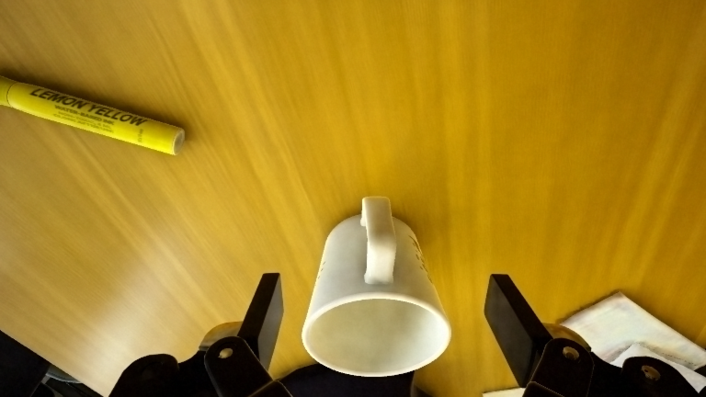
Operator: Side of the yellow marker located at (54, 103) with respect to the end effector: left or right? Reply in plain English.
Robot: Easy: left.
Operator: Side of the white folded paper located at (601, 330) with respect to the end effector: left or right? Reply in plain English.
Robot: Easy: right.
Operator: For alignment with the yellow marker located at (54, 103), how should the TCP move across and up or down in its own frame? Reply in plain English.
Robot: It's 18.9 cm to the left and 6.8 cm up.
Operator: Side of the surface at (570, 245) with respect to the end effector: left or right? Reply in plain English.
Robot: Easy: right.
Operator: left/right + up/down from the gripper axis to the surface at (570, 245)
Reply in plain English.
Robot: The alignment correction needed for the surface at (570, 245) in the gripper frame is 17.5 cm to the right and 5.7 cm down.
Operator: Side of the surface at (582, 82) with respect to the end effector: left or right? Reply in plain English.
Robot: Easy: right.
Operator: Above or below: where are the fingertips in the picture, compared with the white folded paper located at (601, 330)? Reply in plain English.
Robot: The fingertips appear above the white folded paper located at (601, 330) in the picture.
